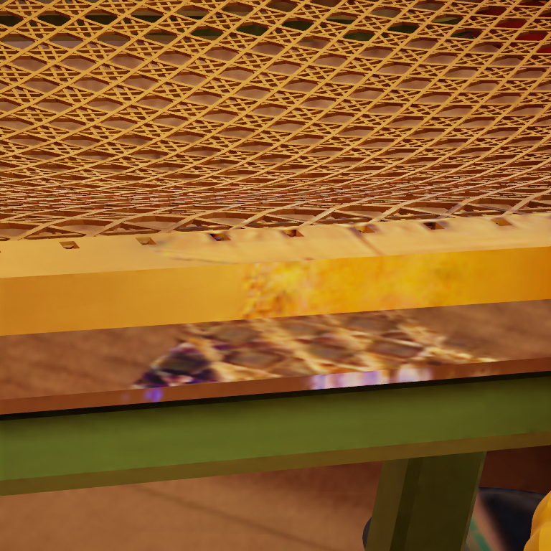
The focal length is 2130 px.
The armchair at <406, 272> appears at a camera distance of 49.4 centimetres.
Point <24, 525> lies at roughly 147.5 centimetres from the camera.
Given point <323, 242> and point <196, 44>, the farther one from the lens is point <196, 44>.
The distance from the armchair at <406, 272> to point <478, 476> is 57.4 centimetres.
